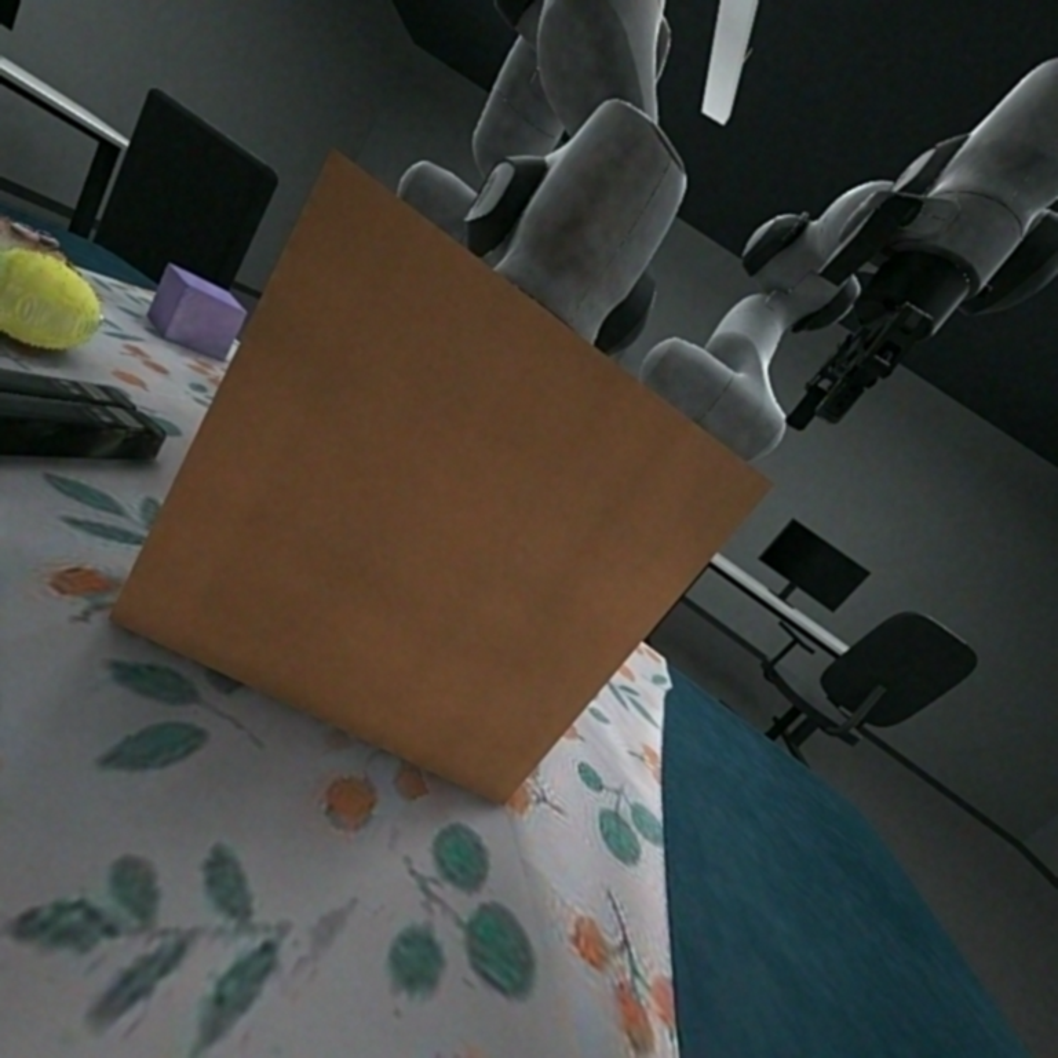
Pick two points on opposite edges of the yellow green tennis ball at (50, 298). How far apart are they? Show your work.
Actual size ≈ 6.6 cm
Edge pixels: (50, 256), (50, 346)
Size in the image = 346 − 256 = 90 px
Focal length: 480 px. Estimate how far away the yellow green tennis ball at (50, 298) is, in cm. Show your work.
Distance from the camera = focal length × actual size / size in the image = 480 × 6.6 / 90 = 35.2 cm
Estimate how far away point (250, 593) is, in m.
0.220
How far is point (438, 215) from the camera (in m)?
0.767
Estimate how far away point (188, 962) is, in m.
0.145
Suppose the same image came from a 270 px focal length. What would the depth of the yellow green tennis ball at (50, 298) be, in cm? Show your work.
Distance from the camera = focal length × actual size / size in the image = 270 × 6.6 / 90 = 19.8 cm
